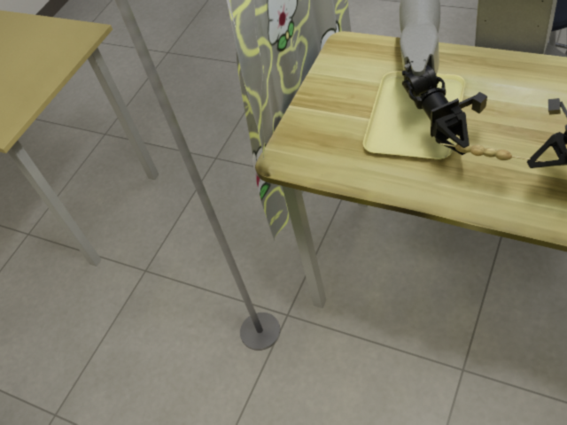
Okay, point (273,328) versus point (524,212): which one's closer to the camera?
That's point (524,212).

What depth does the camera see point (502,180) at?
Depth: 1.49 m.

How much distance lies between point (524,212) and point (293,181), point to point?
It comes to 0.54 m.

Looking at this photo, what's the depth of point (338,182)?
The camera is 1.57 m from point (338,182).

